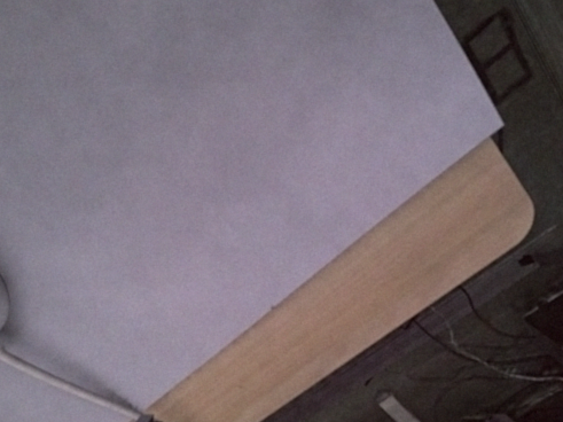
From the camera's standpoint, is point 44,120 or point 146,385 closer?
point 44,120

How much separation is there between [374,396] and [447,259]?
1.066m

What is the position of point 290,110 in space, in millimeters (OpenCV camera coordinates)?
(6, -62, 179)

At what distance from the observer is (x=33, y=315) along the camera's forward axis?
0.703 feet

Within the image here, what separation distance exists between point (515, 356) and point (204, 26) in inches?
53.93

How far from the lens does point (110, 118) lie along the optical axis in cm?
18.1

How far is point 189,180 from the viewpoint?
0.621 feet

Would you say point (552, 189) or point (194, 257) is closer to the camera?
point (194, 257)

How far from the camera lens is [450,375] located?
38.94 inches

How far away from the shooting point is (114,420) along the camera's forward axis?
0.778 feet

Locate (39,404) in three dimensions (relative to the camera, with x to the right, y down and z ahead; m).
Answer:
(-0.217, 0.174, 0.234)

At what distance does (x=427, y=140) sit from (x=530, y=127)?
34.88 inches

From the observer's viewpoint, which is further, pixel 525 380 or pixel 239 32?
pixel 525 380

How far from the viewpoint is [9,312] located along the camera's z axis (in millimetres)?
214

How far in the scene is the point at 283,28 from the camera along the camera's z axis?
0.169 m

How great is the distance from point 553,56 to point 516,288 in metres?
0.686

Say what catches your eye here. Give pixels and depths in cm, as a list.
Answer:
- power cord (67, 384): 21.2 cm

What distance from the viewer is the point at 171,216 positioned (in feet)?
0.640
